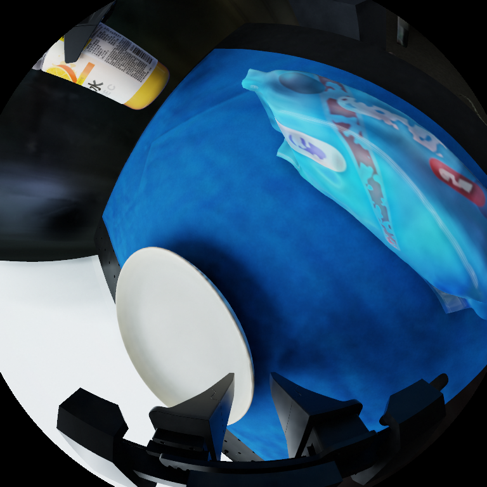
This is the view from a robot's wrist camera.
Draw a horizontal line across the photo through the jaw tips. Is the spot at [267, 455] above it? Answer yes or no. No.
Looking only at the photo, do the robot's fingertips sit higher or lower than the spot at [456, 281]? Lower.
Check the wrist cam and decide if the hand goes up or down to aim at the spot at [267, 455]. down
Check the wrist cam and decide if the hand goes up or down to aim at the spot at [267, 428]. down
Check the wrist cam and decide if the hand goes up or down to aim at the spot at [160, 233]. up
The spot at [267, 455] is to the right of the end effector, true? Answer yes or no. Yes.
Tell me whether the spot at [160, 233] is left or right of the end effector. left
